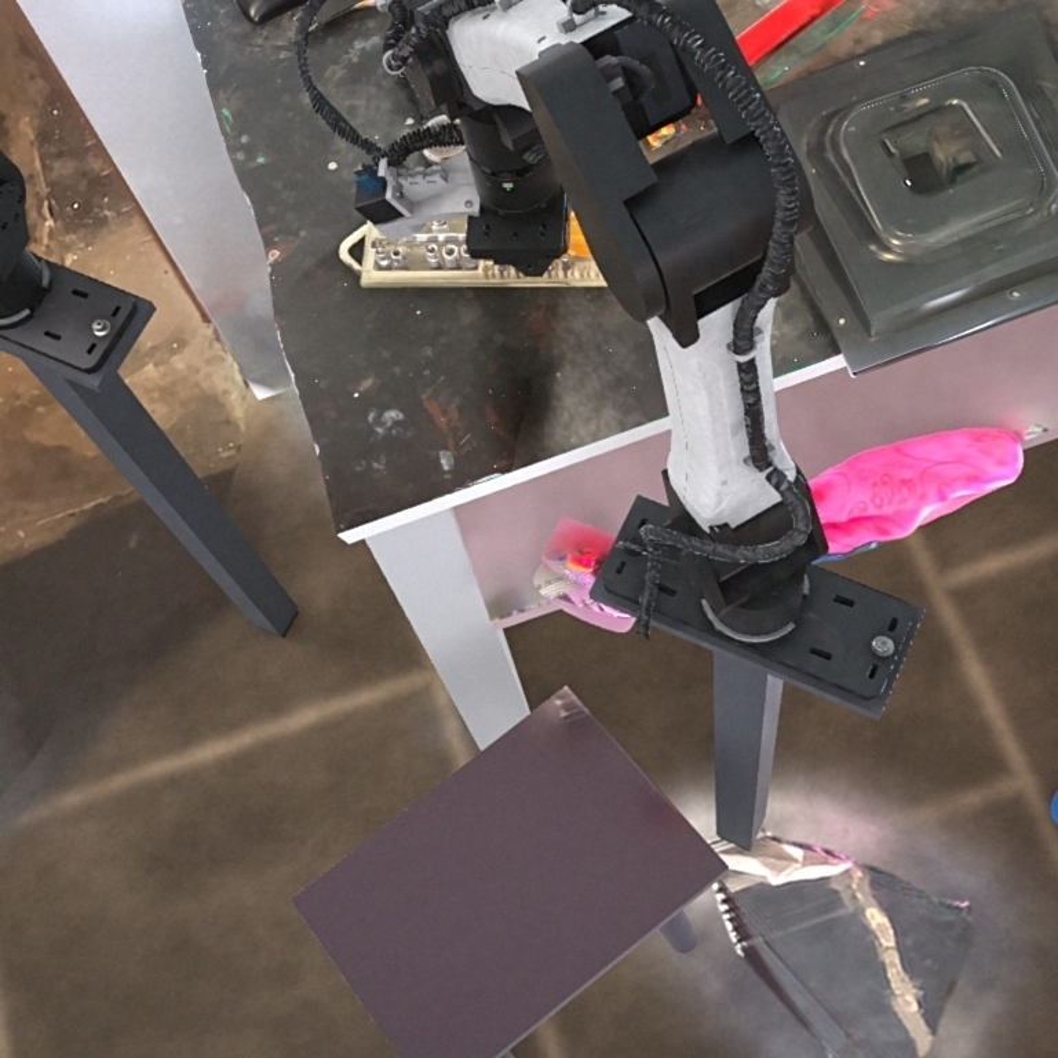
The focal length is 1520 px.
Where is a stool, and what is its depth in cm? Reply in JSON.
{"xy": [469, 978], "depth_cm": 123.5}
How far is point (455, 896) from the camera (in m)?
1.263
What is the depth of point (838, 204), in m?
1.121
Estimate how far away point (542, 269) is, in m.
1.097
